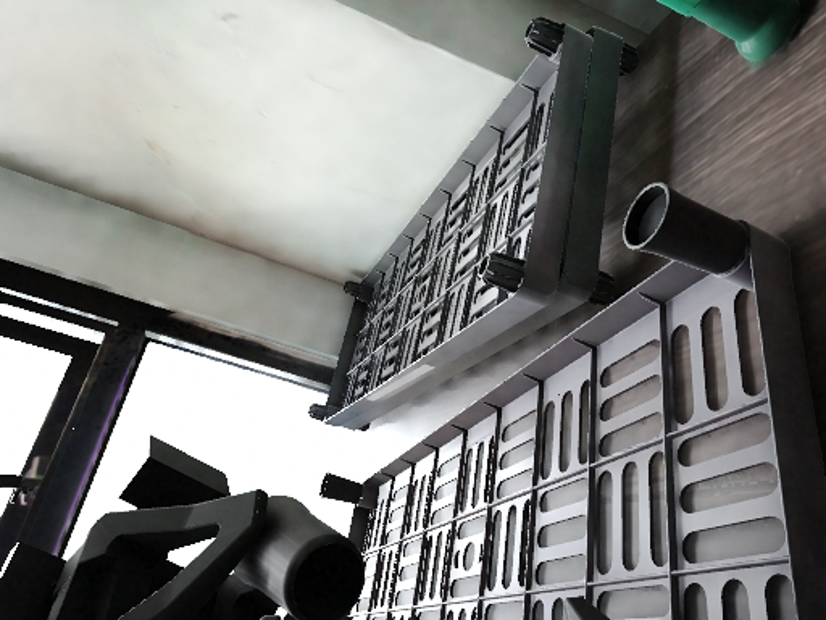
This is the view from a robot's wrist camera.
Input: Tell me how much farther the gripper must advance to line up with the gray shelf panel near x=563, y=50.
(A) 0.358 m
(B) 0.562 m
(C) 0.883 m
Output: (A)
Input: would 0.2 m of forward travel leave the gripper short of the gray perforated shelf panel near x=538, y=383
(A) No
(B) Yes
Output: (B)
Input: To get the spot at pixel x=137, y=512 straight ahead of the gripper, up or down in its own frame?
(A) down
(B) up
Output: (A)
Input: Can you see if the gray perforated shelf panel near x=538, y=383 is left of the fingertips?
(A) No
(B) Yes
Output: (A)
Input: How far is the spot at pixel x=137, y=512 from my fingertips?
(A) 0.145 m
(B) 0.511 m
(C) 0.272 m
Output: (A)
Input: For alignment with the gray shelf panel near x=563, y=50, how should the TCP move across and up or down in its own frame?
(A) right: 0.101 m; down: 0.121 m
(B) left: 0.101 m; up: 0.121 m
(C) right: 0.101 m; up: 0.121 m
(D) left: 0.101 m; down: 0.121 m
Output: (C)
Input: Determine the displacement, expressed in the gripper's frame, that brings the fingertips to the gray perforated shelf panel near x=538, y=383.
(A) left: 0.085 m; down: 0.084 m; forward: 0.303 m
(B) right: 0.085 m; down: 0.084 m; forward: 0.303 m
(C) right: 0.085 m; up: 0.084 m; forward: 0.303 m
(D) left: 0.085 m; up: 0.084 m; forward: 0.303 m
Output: (B)
